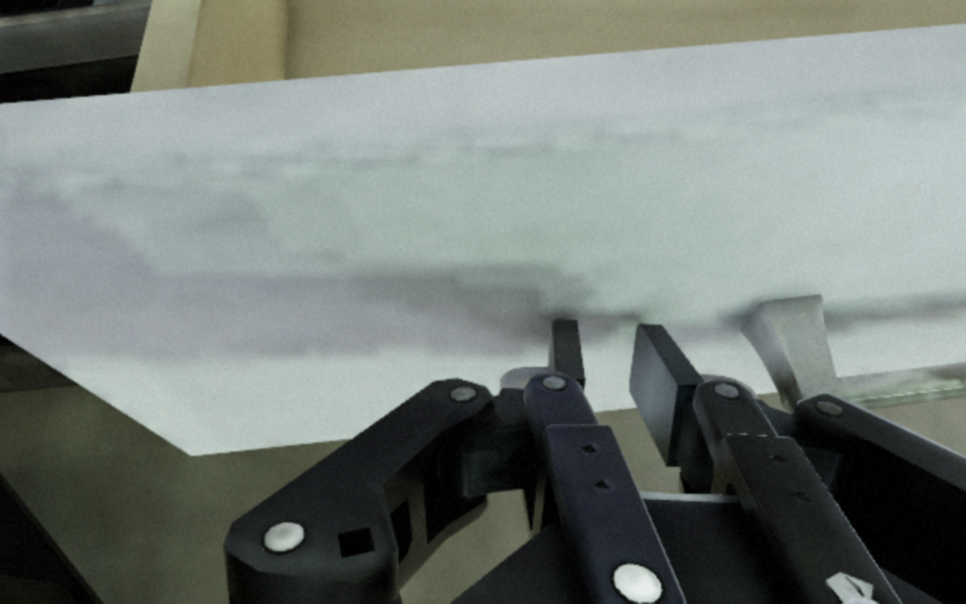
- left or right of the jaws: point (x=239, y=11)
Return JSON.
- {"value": "left"}
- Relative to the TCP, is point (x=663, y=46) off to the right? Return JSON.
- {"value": true}
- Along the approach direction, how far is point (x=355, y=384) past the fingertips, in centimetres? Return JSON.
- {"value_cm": 1.2}
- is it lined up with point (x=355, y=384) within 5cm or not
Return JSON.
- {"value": false}
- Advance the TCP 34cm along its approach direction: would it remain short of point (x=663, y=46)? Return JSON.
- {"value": false}
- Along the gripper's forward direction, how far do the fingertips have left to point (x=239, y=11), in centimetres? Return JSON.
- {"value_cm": 7.1}
